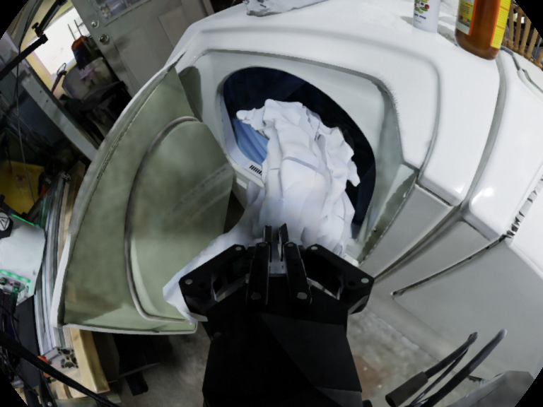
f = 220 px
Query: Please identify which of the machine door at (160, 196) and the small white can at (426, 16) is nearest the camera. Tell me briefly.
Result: The small white can is closer.
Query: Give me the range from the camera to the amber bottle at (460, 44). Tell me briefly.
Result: 15.3 cm or so.
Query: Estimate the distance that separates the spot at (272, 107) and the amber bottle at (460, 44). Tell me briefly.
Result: Estimated: 31.9 cm.
